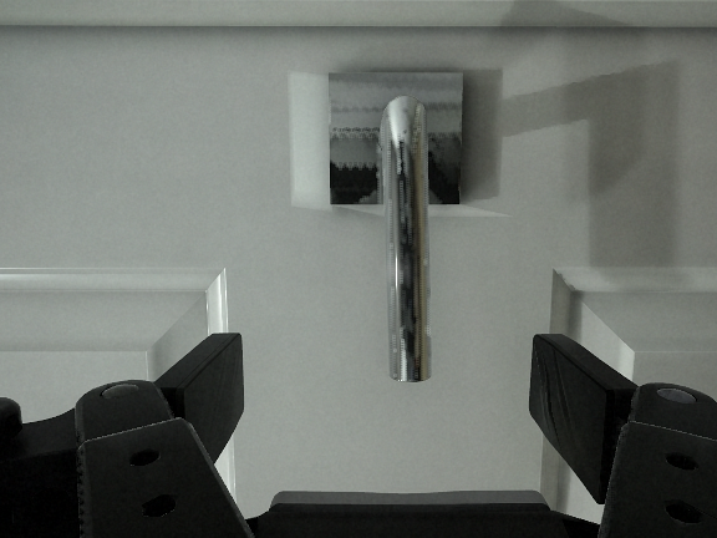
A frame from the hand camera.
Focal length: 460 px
For my depth test, please say which of the point at (415,275) and the point at (713,71) is the farther object. Reply in plain English.
=> Between the point at (415,275) and the point at (713,71), the object deeper in the scene is the point at (713,71).
what is distance of the point at (361,369) to the camera
Reply in plain English.
=> The depth at the point at (361,369) is 25.7 cm.
The point at (126,314) — depth? Reply in plain English.
=> From the lens, the point at (126,314) is about 26.6 cm away.
Along the viewing direction, how far away is the point at (21,82)? Reply in plain English.
=> In this image, the depth of the point at (21,82) is roughly 23.9 cm.
How far is the point at (187,126) to the point at (177,282)? Reply in plain English.
=> Taking depth into account, the point at (187,126) and the point at (177,282) are 8.3 cm apart.
